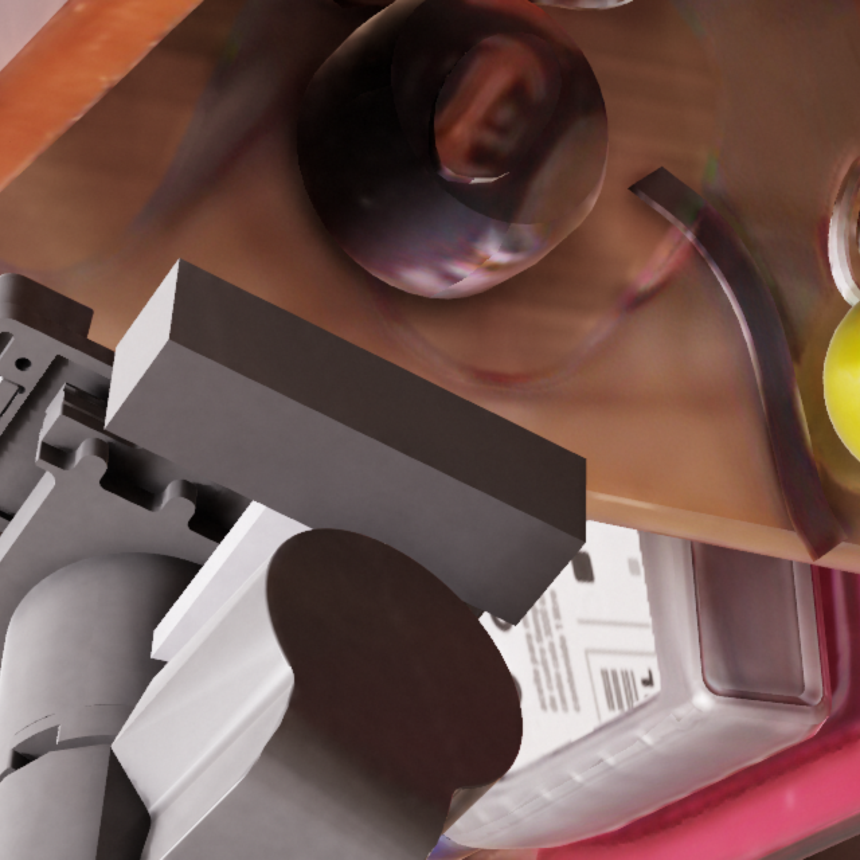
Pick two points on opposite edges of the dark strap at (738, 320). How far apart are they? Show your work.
Real size ≈ 12.0 cm
Edge pixels: (663, 166), (845, 539)
Size in pixels = √((845 - 663)² + (539 - 166)²) = 415 px
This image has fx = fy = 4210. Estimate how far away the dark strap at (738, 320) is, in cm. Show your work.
Distance = focal length × real size / size in pixels = 4210 × 12.0 / 415 = 121.7 cm
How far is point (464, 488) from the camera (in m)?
0.786
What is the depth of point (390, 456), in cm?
78.2
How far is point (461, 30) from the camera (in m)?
1.140
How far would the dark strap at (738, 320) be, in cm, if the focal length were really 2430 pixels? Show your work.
Distance = focal length × real size / size in pixels = 2430 × 12.0 / 415 = 70.3 cm
